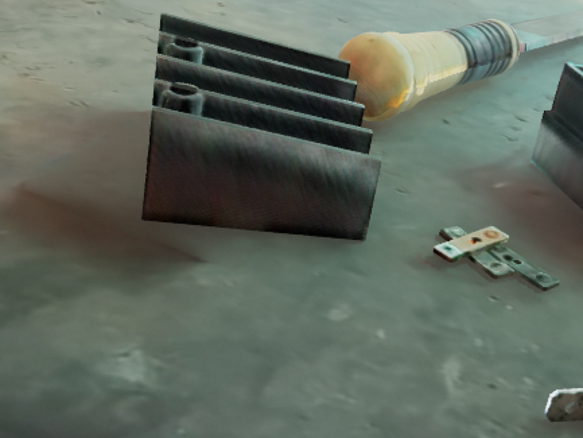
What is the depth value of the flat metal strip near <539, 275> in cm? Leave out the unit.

34

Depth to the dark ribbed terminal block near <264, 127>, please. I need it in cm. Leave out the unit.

34

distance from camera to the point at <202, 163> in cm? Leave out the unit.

33

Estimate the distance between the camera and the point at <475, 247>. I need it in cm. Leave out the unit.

34

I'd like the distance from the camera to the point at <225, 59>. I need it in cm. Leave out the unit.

38

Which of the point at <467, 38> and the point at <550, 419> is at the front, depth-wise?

point at <550, 419>

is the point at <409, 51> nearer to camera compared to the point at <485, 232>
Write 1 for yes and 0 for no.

0

